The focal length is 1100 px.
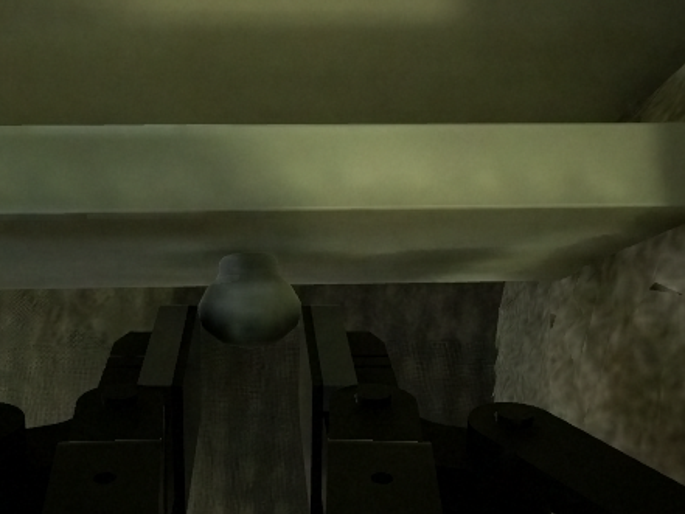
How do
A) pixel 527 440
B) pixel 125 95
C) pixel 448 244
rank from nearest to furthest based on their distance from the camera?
pixel 527 440, pixel 448 244, pixel 125 95

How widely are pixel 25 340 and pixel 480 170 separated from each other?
54.3cm

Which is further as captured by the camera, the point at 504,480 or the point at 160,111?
the point at 160,111

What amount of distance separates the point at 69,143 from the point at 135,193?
0.038ft

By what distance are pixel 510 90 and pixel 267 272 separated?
0.263 ft

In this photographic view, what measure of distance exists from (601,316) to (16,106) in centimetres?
12.3

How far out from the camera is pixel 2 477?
138 millimetres

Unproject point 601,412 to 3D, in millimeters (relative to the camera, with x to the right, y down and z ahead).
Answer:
(46, 28, 202)

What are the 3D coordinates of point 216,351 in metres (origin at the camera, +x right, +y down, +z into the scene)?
(-0.077, 0.058, 0.671)

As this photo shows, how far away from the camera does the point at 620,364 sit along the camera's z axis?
0.639ft

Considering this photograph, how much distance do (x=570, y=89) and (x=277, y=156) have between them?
105 mm

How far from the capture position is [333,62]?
0.23 meters

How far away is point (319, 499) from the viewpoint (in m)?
0.16

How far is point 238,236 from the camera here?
173 millimetres

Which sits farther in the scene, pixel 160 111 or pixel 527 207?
pixel 160 111

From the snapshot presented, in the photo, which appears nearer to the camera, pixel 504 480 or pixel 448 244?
pixel 504 480

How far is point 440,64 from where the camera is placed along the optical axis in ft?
0.78

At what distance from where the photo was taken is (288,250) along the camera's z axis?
188mm

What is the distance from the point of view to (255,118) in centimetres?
22.8

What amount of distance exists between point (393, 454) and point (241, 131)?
53 millimetres

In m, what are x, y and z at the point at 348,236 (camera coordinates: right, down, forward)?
(0.001, -0.003, 0.176)

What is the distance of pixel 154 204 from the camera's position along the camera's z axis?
15.1cm

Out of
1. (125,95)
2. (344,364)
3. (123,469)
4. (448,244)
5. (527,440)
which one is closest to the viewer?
(123,469)
